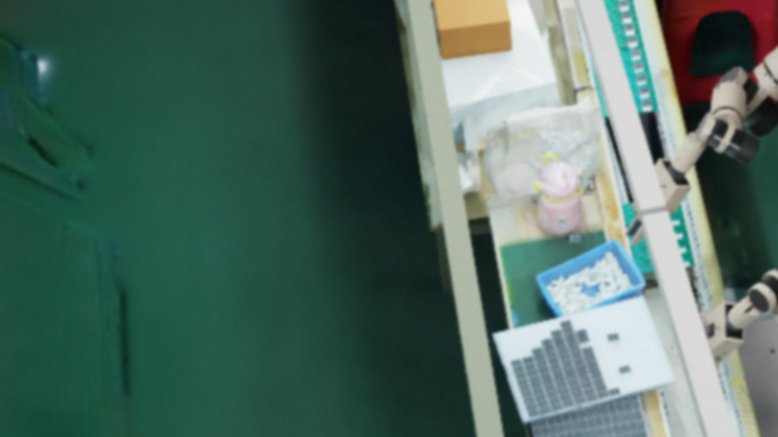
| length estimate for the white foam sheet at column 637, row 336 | 1.0ft |
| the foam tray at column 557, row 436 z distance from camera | 14.7ft |
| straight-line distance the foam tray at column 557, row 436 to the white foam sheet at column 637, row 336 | 0.9ft |
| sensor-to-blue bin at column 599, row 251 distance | 15.6ft |
